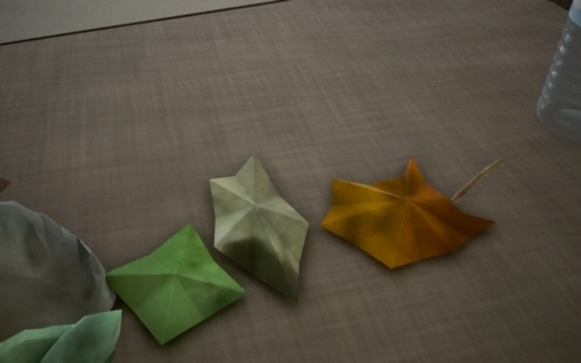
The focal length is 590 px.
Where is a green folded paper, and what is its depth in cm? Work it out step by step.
Pixel: (154, 286)
Endpoints: (132, 309), (213, 260)
Size in pixels = sqrt((213 - 132)^2 + (309 - 260)^2) = 95 px
Actual size: about 5.3 cm
Depth = focal length * actual size / size in pixels = 590 * 5.3 / 95 = 32.9 cm
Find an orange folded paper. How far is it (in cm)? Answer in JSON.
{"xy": [388, 232], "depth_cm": 35.9}
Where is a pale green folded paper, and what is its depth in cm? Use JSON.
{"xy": [266, 218], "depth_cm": 35.5}
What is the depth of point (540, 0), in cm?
65.5
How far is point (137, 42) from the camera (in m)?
0.555
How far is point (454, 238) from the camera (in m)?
0.361
